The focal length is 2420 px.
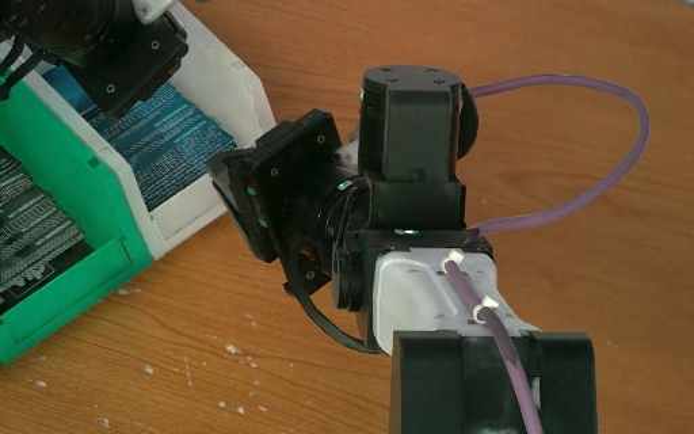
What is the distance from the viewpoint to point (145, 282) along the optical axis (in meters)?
1.568

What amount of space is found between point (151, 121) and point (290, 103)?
10.3cm

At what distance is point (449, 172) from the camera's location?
54.06 inches

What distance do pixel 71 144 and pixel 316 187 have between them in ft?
0.613

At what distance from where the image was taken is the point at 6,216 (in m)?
1.556

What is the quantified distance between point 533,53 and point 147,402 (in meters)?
0.390

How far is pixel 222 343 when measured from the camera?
5.083 feet

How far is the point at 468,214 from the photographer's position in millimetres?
1623

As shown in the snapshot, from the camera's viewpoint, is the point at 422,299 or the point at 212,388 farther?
the point at 212,388

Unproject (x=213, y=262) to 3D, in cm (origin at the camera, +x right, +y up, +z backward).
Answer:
(-8.7, -3.0, -158.1)

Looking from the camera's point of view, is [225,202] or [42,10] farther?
[225,202]

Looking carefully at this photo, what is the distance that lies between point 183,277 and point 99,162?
103 millimetres

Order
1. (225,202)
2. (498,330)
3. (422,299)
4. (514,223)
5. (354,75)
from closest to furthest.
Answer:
(498,330), (422,299), (514,223), (225,202), (354,75)

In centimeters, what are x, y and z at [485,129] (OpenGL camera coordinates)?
(9.5, 6.0, -166.2)

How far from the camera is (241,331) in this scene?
1556 millimetres

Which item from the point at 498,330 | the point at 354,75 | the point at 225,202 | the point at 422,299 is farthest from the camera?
the point at 354,75

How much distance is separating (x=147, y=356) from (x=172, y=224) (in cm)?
8.6

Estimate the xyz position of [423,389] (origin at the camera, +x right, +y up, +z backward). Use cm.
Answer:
(3.4, -7.7, -108.6)

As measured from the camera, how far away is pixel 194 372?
1.536 metres

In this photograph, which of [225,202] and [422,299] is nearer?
[422,299]

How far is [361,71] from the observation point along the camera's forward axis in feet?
5.505

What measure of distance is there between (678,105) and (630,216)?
0.337ft

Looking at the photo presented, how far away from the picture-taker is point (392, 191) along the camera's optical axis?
1.346m
